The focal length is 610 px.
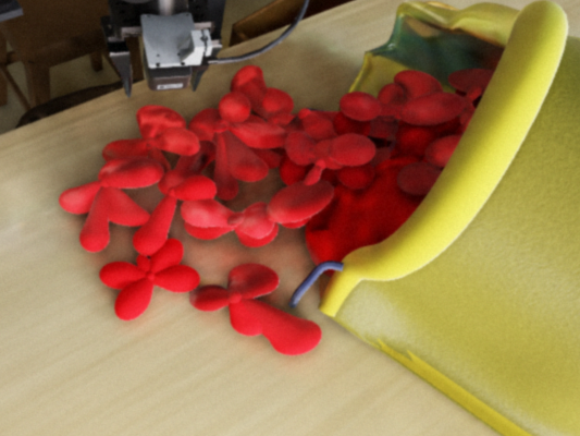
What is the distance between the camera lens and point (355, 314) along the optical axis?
70.7 cm

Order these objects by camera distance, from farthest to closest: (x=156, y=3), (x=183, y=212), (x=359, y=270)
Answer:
1. (x=183, y=212)
2. (x=359, y=270)
3. (x=156, y=3)

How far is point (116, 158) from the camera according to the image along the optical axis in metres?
0.726

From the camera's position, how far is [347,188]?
0.742 meters

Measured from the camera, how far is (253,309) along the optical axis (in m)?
0.676

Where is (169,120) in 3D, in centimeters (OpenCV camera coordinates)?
(-15.2, -12.2, 76.3)

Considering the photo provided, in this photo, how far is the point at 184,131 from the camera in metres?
0.760

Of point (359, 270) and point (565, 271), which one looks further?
point (359, 270)

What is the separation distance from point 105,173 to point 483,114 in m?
0.419

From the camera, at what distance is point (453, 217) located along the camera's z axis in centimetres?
56.1

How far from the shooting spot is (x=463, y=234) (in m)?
0.584

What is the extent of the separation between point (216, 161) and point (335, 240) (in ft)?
0.589

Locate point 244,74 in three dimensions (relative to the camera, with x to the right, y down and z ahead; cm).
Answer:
(-6.2, -19.3, 82.7)

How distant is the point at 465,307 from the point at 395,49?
44.7 cm

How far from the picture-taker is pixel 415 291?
668 millimetres

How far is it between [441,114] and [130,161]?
36.6 cm

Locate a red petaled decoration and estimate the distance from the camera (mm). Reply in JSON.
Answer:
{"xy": [135, 173], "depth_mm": 711}

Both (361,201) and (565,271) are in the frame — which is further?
(361,201)
